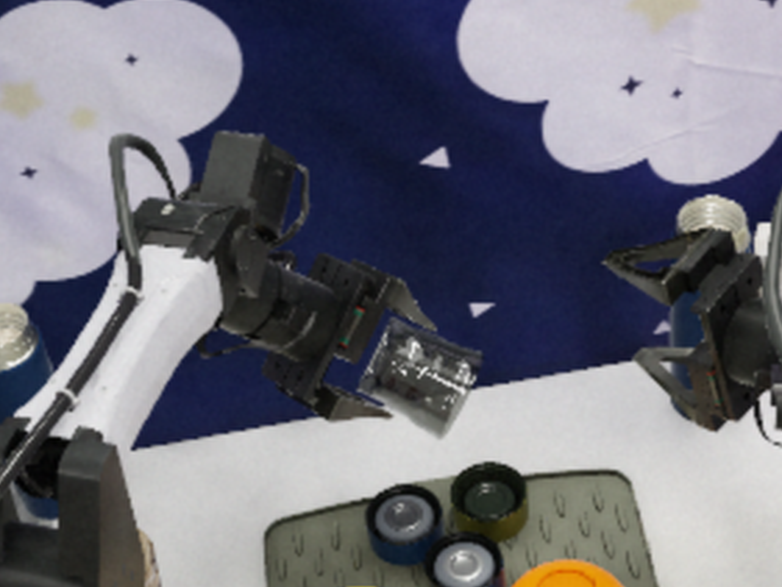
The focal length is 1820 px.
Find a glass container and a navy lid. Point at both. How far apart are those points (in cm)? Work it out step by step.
Glass container: at (421, 382), depth: about 134.3 cm
Navy lid: at (452, 574), depth: about 147.1 cm
Gap across the image: about 15.9 cm
Depth gap = 147.1 - 134.3 = 12.8 cm
Straight-line distance = sqrt(gap across the image^2 + depth gap^2) = sqrt(15.9^2 + 12.8^2) = 20.4 cm
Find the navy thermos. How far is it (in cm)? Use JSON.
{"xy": [29, 363], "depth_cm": 148.4}
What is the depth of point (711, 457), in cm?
156.8
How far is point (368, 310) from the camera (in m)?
1.30
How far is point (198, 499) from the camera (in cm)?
161.0
